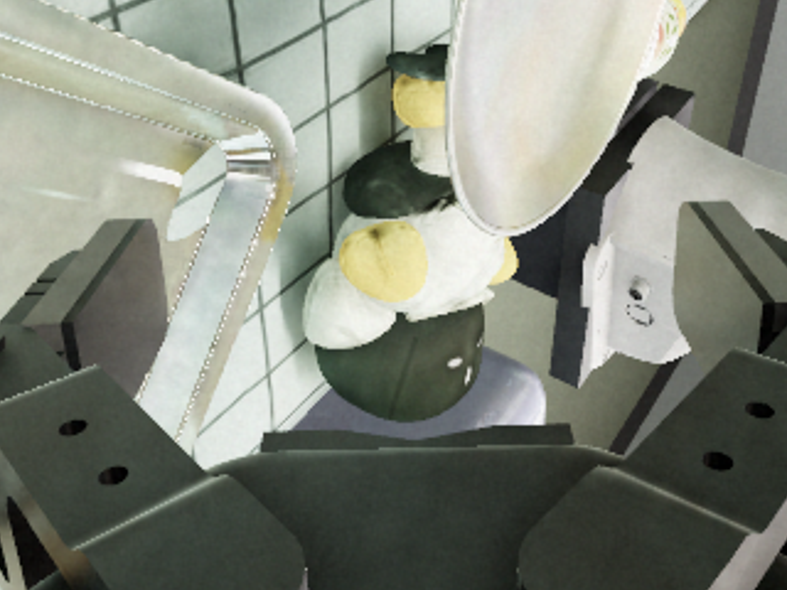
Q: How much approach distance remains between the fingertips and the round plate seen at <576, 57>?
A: 13 cm along the approach axis.
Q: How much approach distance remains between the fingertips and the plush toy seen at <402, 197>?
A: 20 cm along the approach axis.
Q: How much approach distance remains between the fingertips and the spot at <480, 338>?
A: 21 cm along the approach axis.
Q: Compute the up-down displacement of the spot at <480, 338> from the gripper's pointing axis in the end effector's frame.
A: Looks like 14 cm down.
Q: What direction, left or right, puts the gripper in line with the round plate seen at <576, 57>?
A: Easy: right.
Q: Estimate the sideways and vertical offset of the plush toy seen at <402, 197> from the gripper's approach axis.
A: Move 1 cm left and 7 cm down.
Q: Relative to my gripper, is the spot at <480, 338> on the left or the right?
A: Easy: right.
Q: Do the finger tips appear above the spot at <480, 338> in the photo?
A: Yes.
